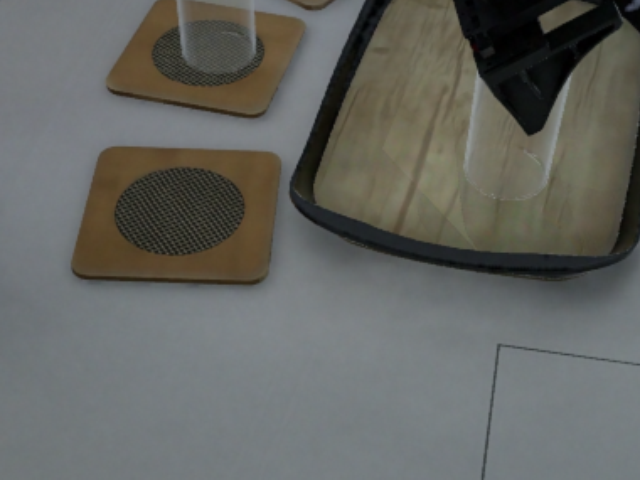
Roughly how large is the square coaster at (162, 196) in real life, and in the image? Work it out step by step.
Actual size ≈ 15.0 cm
Edge pixels: (84, 212), (276, 218)
Size in the image = √((276 - 84)² + (218 - 212)²) = 192 px
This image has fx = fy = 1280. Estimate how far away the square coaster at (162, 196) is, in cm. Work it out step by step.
Distance from the camera = focal length · actual size / size in the image = 1280 · 15.0 / 192 = 100.0 cm
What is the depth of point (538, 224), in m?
1.03
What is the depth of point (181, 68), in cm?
115.3
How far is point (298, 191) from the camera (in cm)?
101.5
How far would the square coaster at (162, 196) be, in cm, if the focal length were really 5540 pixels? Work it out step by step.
Distance from the camera = focal length · actual size / size in the image = 5540 · 15.0 / 192 = 432.8 cm
